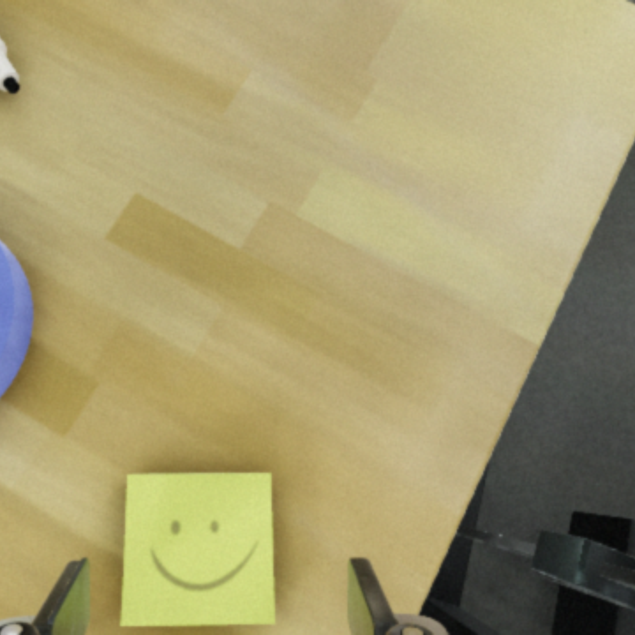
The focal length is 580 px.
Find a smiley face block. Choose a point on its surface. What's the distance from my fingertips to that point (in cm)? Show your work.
Where the fingertips would meet: at (219, 571), depth: about 19.1 cm
Smiley face block: at (175, 561), depth: about 20.2 cm
Ahead = object depth - fingertip depth = 20.2 - 19.1 = 1.1 cm
Right of the fingertips: about -1.6 cm
Down from the fingertips: about 0.1 cm
Straight-line distance = sqrt(ahead^2 + right^2 + down^2) = sqrt(1.1^2 + (-1.6)^2 + 0.1^2) = 1.9 cm
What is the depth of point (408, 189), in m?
0.257
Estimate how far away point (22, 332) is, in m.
0.227
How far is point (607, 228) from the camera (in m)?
1.021
